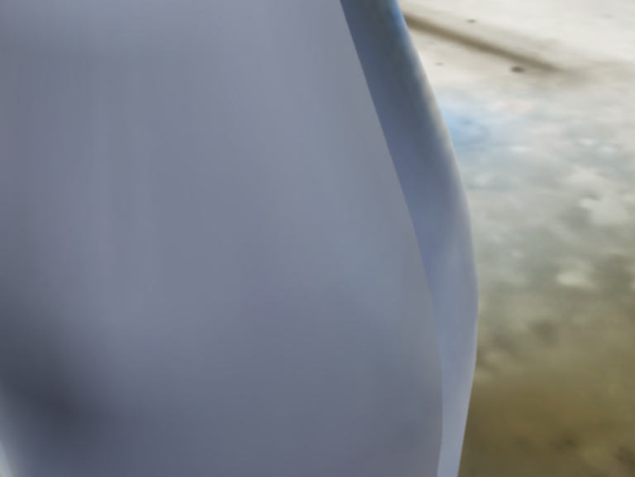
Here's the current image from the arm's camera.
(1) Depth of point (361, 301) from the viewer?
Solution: 6.1cm
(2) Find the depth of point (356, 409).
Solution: 6.4cm
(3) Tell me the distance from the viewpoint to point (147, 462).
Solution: 6.2cm
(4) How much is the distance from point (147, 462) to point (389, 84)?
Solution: 4.0cm
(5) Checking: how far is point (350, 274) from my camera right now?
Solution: 5.9cm
